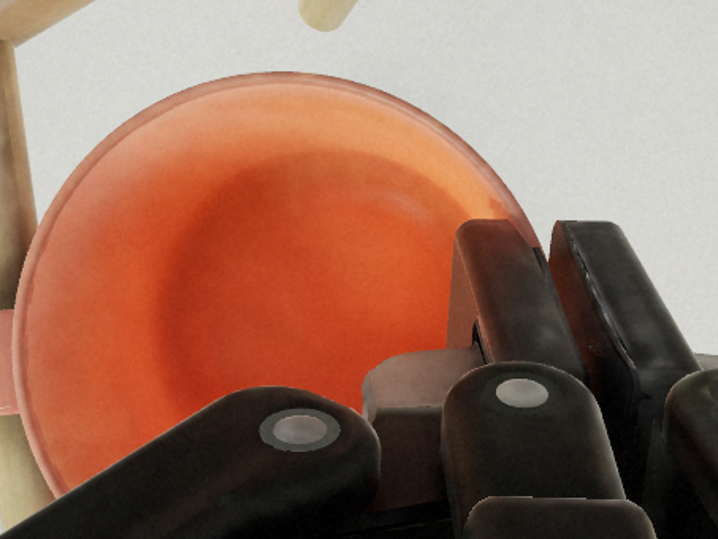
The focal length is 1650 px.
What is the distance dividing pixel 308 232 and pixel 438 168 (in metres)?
0.027

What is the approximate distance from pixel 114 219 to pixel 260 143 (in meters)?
0.021

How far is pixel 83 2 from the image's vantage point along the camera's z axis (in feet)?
0.654

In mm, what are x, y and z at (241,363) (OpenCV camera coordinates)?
(-15, 12, 213)

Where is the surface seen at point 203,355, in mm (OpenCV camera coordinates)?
(-20, 11, 213)

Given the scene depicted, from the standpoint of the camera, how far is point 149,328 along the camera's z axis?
0.682 ft

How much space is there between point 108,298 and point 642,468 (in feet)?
0.244

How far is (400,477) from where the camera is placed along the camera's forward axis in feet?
0.430

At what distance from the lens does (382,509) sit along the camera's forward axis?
0.127 meters

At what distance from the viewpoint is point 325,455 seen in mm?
123

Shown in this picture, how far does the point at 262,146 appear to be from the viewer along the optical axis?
7.84 inches

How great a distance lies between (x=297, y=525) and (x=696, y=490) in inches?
1.24

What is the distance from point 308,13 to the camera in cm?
28.7

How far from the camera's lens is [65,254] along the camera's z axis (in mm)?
180

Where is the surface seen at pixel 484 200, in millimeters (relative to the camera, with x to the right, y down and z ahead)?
(14, -8, 181)

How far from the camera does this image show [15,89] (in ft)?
0.643
